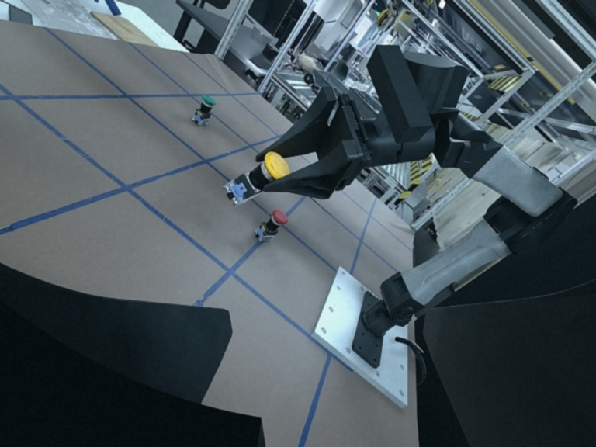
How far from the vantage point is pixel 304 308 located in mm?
631

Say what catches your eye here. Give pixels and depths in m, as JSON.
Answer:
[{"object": "red button", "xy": [276, 220], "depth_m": 0.655}, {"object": "yellow button", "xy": [253, 179], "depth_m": 0.369}, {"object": "green button", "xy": [205, 115], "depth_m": 0.876}]

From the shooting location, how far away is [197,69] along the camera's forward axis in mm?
1181

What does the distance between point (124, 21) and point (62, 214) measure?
1135mm

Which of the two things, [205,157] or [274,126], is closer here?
[205,157]

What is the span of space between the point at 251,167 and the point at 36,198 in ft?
1.666

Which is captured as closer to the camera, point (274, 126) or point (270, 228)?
point (270, 228)

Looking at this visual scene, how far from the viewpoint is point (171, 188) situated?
0.657 meters

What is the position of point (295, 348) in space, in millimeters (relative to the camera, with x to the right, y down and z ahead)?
(-1, 225, 549)

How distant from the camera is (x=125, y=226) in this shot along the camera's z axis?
532mm

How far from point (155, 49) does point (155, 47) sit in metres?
0.014

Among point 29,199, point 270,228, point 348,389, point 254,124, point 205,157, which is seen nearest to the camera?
point 29,199

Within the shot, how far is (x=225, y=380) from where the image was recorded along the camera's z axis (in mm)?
445

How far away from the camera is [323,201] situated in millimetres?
1038

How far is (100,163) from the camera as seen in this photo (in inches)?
23.52

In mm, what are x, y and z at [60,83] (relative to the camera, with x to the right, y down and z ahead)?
(-482, -290, 689)

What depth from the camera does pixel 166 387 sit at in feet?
0.254

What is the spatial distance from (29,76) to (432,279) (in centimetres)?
87.2
